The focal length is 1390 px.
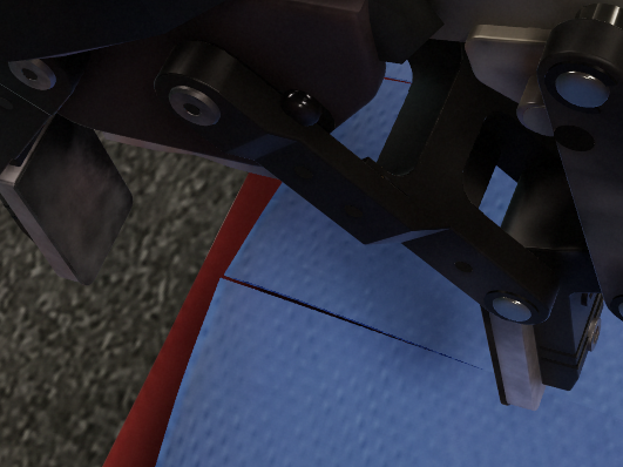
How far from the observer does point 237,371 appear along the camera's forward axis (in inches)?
12.22

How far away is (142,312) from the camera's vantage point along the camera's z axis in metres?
0.946

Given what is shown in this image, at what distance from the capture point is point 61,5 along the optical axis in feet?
0.465

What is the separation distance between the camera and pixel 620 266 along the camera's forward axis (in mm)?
183

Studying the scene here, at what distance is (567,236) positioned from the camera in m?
0.198

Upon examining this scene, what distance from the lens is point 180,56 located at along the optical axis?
0.175 metres

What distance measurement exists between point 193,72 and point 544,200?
0.196 ft

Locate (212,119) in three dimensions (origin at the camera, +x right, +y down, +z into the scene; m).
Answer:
(-0.013, -0.015, 0.178)

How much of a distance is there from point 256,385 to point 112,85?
0.127 meters

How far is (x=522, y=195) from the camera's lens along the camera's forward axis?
0.207 m

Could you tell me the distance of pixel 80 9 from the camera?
143mm

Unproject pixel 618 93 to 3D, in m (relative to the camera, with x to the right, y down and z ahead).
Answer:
(0.033, -0.015, 0.152)

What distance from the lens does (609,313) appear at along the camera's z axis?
304 mm

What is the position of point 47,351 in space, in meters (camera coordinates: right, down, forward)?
(-0.178, 0.079, 0.938)
